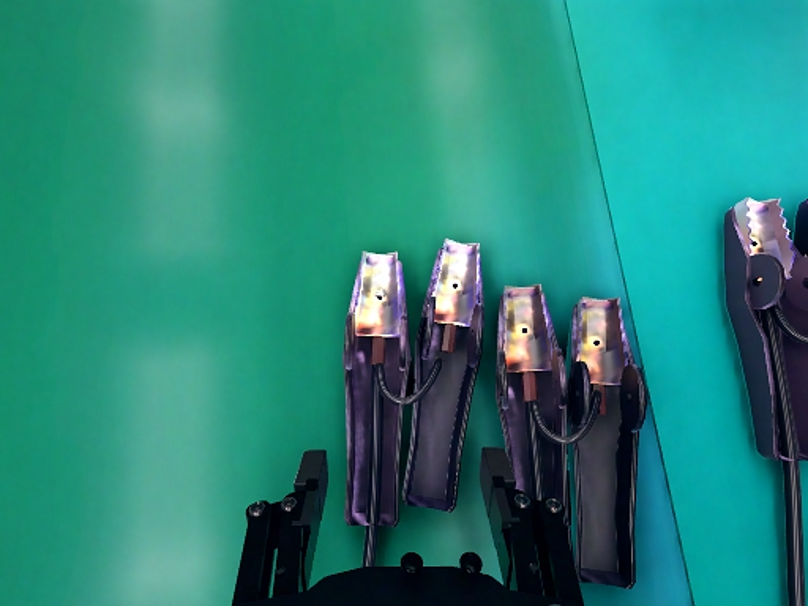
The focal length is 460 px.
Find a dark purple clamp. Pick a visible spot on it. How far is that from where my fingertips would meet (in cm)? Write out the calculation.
Where the fingertips would meet: pixel (404, 464), depth ≈ 17.8 cm
Dark purple clamp: pixel (602, 382), depth ≈ 20.4 cm
Ahead = object depth − fingertip depth = 20.4 − 17.8 = 2.6 cm
Right of the fingertips ≈ 8.8 cm
Down from the fingertips ≈ -2.7 cm
Total distance = √(ahead² + right² + down²) = √(2.6² + 8.8² + (-2.7)²) = 9.6 cm
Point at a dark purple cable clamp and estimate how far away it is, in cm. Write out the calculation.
Pixel: (442, 357)
Opposite edges: (346, 402), (471, 402)
Size in the image = 471 − 346 = 125 px
Real size ≈ 5.3 cm
Distance from the camera = focal length × real size ÷ size in the image = 460 × 5.3 ÷ 125 = 19.5 cm
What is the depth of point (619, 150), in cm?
23.9
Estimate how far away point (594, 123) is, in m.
0.243
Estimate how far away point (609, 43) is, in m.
0.255
